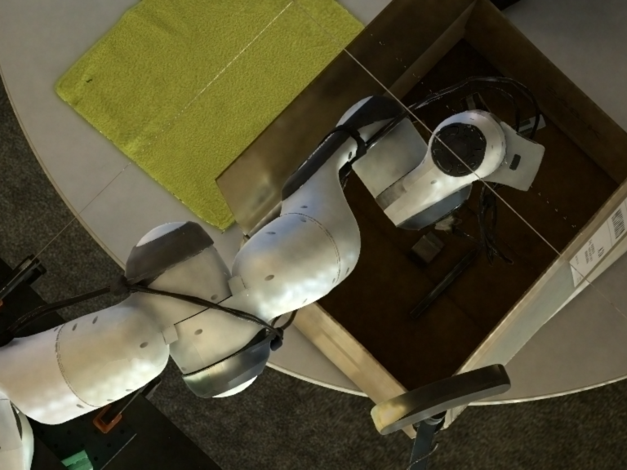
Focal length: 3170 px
The nearer to the camera, of the spot at <89, 363> and the slender pointed rod at <447, 281>, is the spot at <89, 363>.
The stepped metal block at <431, 241> and the slender pointed rod at <447, 281> are 0.06 meters apart.
The segment joining the spot at <464, 184> and the spot at <190, 183> has a length of 0.56 meters.
In the real scene, the spot at <89, 363> and the spot at <288, 152> are separated by 0.51 meters, point to point.
